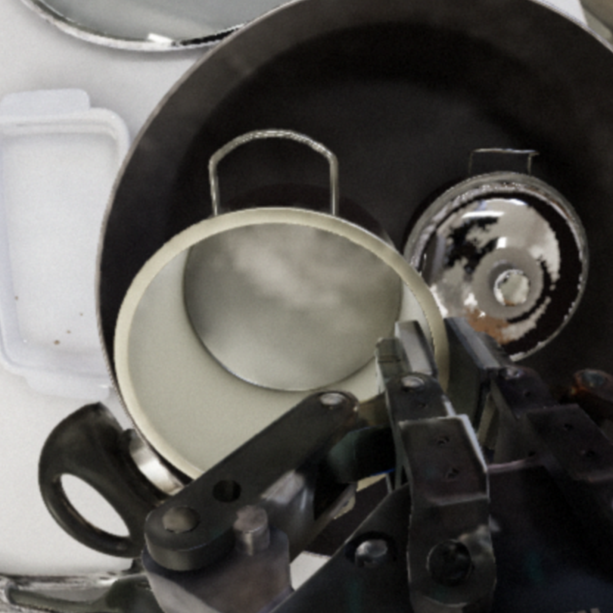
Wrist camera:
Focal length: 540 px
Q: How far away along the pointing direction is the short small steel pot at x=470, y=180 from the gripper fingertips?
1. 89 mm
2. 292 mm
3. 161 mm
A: 1
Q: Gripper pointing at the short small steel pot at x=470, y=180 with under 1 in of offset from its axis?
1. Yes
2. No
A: 2
